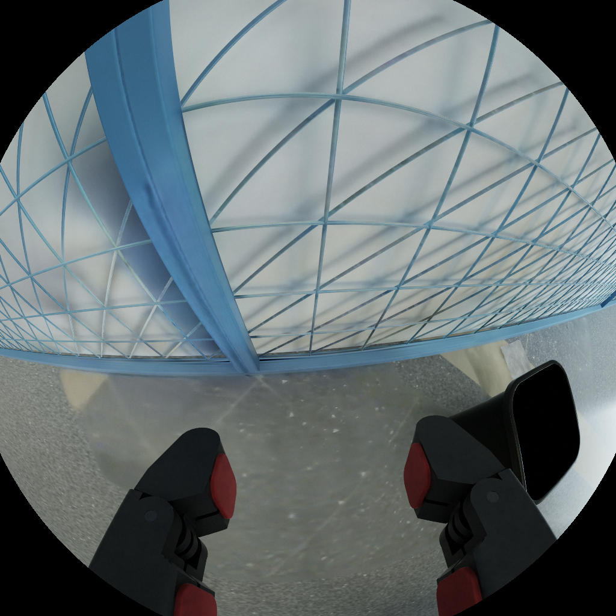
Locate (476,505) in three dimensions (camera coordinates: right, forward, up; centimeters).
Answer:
(6.3, 4.9, -7.4)

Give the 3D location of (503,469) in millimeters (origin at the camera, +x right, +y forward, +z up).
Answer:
(88, 61, -73)

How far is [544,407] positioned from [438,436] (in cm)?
47.5

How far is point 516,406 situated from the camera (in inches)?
13.75

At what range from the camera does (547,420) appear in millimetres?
257

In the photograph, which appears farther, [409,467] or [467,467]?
[409,467]

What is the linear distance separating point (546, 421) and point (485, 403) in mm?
201

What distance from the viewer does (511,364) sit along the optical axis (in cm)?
49.0

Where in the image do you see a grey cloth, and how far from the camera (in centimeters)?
(512, 356), 50.4 centimeters

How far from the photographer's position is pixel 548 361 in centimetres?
25.2

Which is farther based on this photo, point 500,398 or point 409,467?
point 500,398

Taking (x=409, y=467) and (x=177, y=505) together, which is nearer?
(x=177, y=505)

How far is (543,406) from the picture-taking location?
0.275 m

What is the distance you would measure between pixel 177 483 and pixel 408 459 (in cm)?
11.7

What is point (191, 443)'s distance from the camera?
10.0 cm

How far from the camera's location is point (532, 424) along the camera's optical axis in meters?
0.294

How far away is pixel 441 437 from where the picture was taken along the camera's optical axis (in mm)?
94
